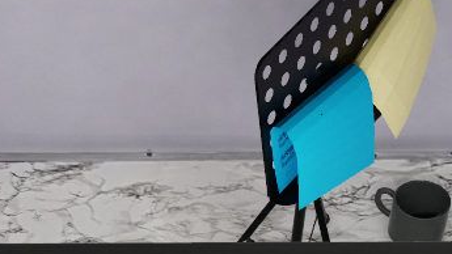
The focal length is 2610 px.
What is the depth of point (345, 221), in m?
4.606
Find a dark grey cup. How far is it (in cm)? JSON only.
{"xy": [430, 217], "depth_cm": 449.8}
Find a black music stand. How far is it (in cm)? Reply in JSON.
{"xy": [319, 75], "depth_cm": 411.0}
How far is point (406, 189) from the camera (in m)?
4.560
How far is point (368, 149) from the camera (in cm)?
410.6
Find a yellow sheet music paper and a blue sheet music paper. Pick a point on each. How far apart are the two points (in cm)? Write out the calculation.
Yellow sheet music paper: at (401, 26), depth ≈ 412.1 cm
Blue sheet music paper: at (322, 143), depth ≈ 399.6 cm
Difference across the image ≈ 23.4 cm
Depth difference = 412.1 − 399.6 = 12.5 cm
Distance = √(difference across the image² + depth difference²) = √(23.4² + 12.5²) = 26.5 cm
